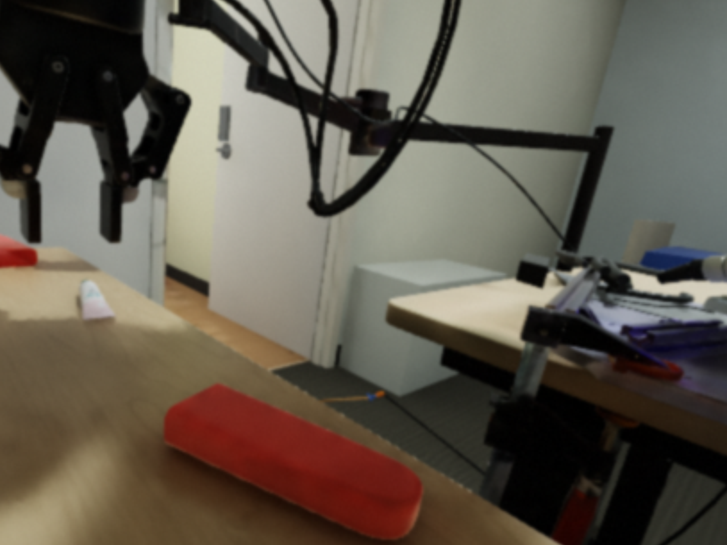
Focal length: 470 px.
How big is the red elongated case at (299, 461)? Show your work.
Real span ~ 11.3 cm
Endpoints: (173, 405), (417, 514)
Span in the image = sqrt((417 - 173)**2 + (514 - 405)**2) = 267 px
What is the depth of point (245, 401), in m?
0.227
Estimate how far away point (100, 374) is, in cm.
27.9
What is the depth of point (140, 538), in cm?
16.3
